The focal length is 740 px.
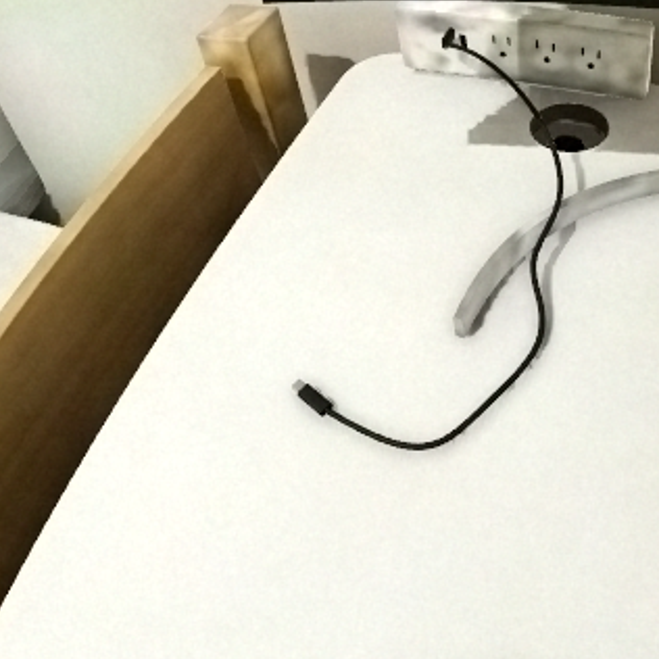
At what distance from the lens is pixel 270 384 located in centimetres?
47.1

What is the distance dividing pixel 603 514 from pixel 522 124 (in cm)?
33.3

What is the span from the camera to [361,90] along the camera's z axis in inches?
25.12

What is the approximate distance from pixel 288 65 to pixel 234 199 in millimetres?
136

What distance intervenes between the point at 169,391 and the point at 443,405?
0.182m

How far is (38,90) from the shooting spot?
41.33 inches

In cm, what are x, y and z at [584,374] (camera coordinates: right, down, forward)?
(15.1, 2.9, 42.0)

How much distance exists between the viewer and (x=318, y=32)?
28.41 inches

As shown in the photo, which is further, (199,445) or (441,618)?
(199,445)

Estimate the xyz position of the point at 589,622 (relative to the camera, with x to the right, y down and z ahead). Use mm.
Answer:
(124, 151, 336)

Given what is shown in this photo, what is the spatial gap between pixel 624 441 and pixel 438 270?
0.174 m

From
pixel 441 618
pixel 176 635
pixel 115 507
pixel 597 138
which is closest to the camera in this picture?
pixel 441 618

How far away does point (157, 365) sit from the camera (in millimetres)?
502

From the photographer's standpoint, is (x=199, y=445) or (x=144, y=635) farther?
(x=199, y=445)

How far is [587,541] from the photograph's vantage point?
361 mm

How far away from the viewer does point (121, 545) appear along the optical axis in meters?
0.426

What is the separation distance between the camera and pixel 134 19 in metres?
0.829
